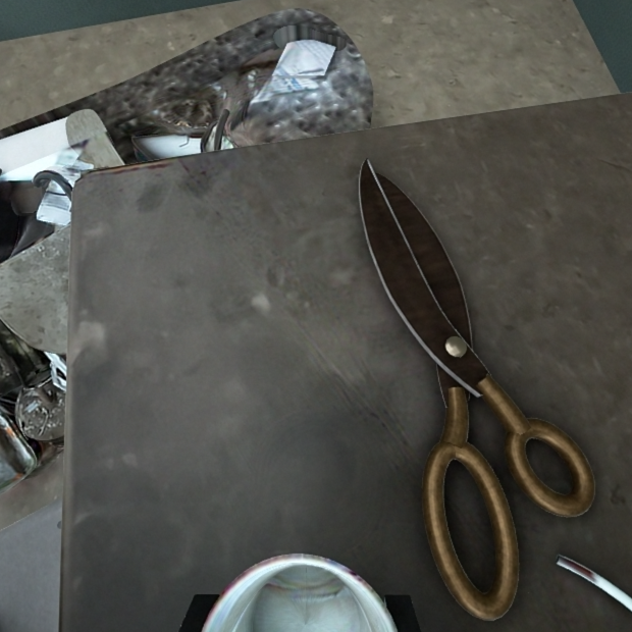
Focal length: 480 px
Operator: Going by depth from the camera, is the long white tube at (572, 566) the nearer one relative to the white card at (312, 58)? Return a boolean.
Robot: true
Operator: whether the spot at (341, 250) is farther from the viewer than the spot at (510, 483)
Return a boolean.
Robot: true
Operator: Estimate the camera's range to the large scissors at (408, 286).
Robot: roughly 29.5 centimetres
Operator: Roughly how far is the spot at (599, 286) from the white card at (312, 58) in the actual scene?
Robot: roughly 93.7 centimetres
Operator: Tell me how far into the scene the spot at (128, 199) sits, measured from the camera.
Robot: roughly 33.4 centimetres
